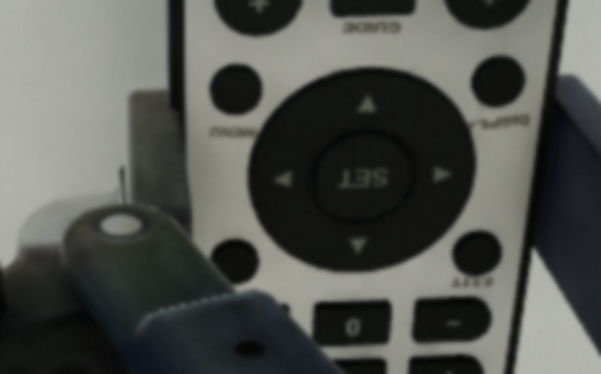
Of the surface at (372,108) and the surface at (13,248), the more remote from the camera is the surface at (13,248).
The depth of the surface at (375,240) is 0.166 metres.
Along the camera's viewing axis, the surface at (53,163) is 0.237 metres out.
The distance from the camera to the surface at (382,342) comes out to 0.174 metres.
